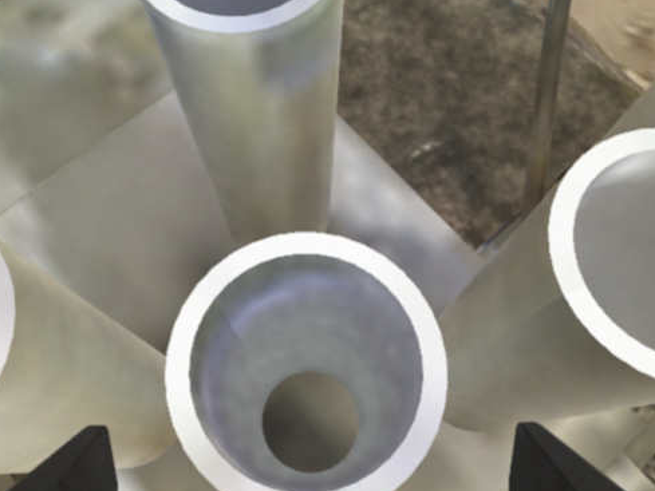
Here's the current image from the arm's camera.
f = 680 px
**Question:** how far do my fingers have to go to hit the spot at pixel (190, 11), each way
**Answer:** 24 mm left; 57 mm up; 58 mm forward.

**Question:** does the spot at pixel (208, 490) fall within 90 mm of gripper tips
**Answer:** No.

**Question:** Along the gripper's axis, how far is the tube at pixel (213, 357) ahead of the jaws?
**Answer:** 28 mm.

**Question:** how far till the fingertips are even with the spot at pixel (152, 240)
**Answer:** 179 mm.

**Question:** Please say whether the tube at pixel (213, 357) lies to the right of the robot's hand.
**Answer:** No.

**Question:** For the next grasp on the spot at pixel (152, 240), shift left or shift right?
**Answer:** Left.

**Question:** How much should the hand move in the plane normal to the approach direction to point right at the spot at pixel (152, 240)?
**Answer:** 66 mm left; 60 mm down.

